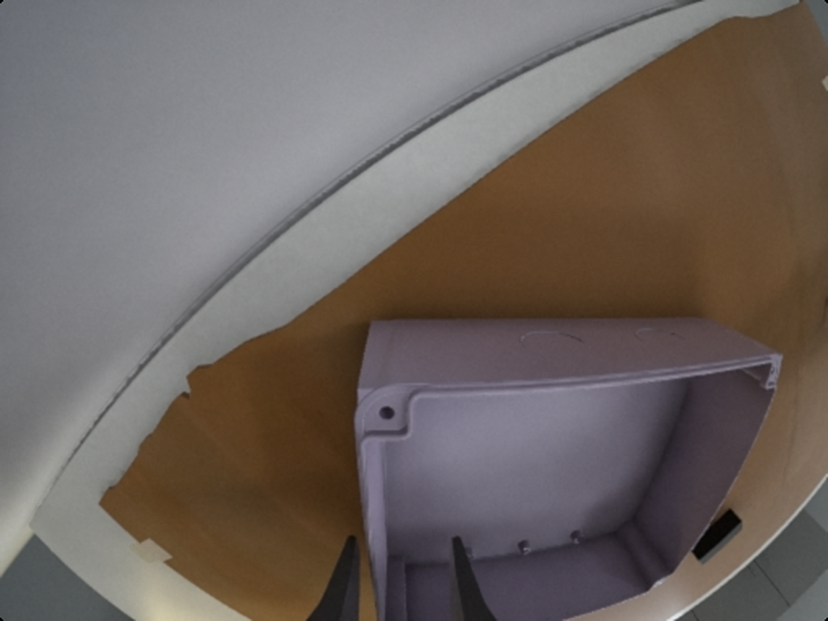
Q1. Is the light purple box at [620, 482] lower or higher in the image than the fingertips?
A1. higher

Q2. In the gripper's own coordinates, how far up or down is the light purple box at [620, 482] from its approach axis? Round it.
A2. 1 inch down

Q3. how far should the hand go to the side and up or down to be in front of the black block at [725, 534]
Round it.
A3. 10 inches right; 5 inches down

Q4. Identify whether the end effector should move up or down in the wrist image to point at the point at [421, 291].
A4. up

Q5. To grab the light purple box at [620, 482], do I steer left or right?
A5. right

